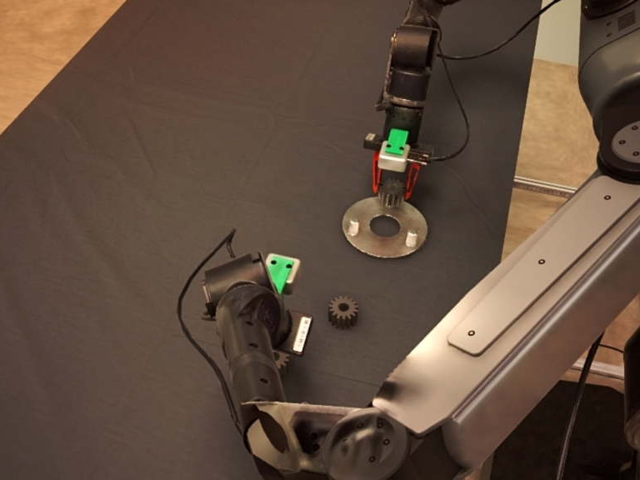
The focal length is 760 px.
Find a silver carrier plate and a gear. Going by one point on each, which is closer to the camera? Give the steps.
Silver carrier plate: pixel (412, 239), depth ≈ 118.6 cm
Gear: pixel (346, 316), depth ≈ 107.4 cm
Comparison: 107.4 < 118.6
Answer: gear
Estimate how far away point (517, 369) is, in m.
0.554
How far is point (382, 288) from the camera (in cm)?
114.4
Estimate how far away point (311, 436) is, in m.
0.556
